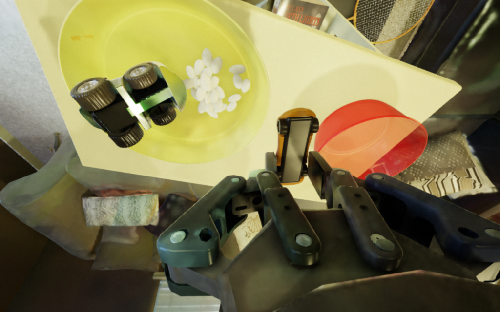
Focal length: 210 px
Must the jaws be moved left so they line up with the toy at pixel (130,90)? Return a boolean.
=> True
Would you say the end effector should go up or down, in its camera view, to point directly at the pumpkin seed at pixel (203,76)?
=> Up
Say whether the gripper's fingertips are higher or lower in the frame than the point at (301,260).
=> Higher
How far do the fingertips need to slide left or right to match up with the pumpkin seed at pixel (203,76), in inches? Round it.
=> 3 inches to the left
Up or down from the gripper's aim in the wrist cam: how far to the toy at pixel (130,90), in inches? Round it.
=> 2 inches up
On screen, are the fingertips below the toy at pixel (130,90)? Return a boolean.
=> True
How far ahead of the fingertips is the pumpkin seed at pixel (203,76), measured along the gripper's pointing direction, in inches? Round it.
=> Approximately 2 inches
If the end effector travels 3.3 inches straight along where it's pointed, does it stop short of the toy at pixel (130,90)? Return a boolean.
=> False
